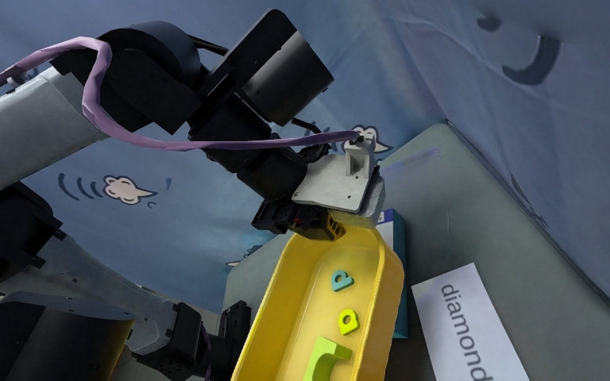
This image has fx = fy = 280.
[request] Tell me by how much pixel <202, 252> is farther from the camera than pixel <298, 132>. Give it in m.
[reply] ~0.176 meters
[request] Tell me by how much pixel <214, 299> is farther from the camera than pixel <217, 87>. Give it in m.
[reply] ~0.575 meters
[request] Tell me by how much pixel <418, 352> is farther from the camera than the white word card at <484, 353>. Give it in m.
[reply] ~0.041 meters
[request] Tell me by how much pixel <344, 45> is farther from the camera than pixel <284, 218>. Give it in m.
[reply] ~0.154 meters
